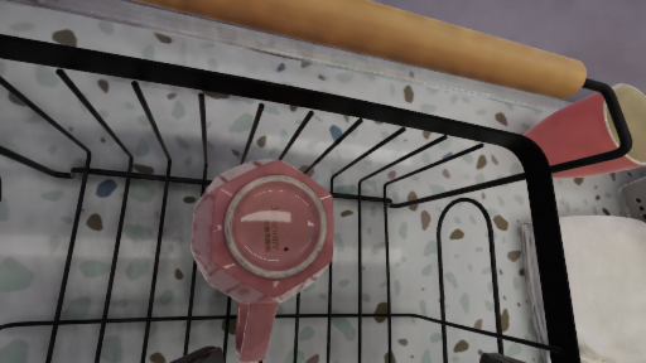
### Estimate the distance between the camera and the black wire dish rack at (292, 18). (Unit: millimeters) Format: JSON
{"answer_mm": 113}

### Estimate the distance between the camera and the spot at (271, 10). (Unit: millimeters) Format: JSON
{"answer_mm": 110}

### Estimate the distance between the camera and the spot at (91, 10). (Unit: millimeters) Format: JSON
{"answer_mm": 299}

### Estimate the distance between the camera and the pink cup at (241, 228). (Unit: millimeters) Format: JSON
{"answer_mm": 151}

